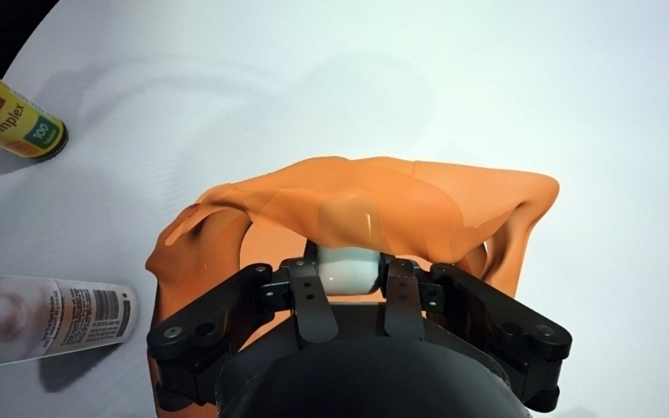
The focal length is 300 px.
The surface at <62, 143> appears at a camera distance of 29 cm.
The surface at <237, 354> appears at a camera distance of 9 cm.
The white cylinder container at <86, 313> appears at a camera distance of 20 cm.
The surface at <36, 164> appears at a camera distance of 29 cm.
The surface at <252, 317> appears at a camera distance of 13 cm.
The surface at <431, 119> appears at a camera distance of 31 cm.
